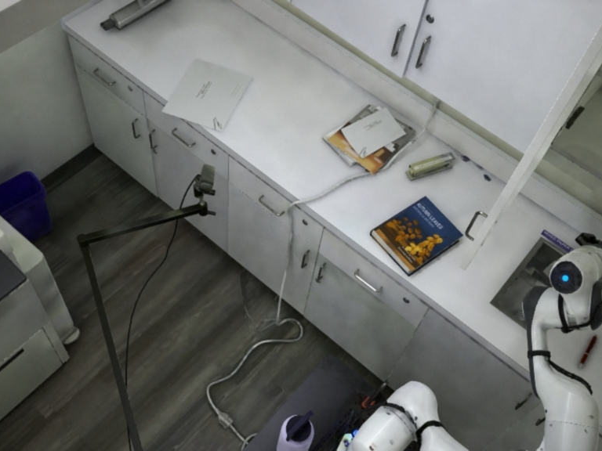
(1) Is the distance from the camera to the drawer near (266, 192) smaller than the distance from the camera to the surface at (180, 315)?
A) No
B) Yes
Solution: B
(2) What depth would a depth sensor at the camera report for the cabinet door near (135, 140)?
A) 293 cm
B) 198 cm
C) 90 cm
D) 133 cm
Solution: A
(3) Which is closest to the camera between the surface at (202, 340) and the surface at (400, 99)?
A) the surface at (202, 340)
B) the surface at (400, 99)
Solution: B
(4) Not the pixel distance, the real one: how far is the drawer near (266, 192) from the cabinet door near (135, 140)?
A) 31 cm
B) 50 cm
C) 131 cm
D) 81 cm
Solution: D
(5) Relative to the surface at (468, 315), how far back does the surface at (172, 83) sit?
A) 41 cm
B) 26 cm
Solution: A
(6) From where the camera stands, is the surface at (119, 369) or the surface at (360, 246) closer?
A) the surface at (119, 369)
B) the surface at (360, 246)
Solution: A
